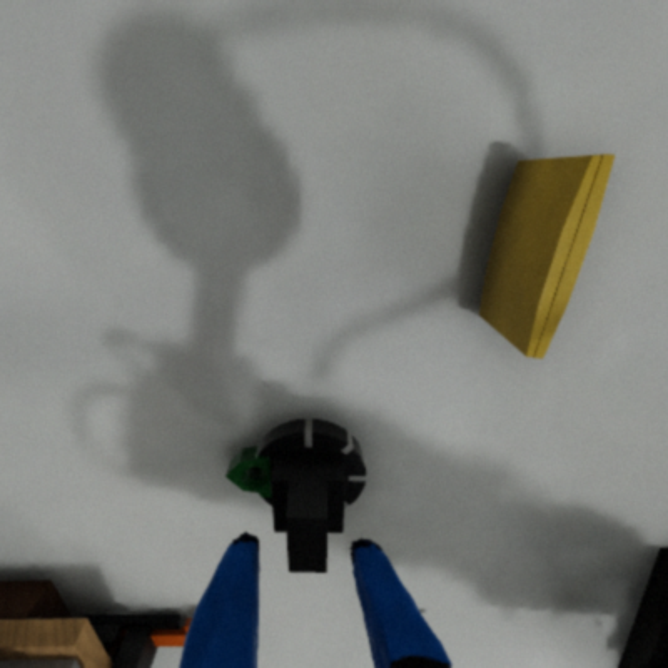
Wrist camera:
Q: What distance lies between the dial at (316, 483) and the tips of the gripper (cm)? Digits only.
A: 1.8
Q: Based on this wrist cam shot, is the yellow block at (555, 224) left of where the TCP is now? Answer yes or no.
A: no
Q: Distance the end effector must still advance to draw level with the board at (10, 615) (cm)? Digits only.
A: 1.7
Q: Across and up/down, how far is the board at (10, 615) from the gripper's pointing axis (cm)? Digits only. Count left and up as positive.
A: 12.9, -7.2
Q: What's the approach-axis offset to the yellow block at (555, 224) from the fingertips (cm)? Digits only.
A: 0.6
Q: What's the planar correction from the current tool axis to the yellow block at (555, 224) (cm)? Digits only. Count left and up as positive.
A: -5.4, 9.4
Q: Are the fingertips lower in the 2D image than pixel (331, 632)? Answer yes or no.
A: no
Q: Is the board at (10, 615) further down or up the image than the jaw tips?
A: down
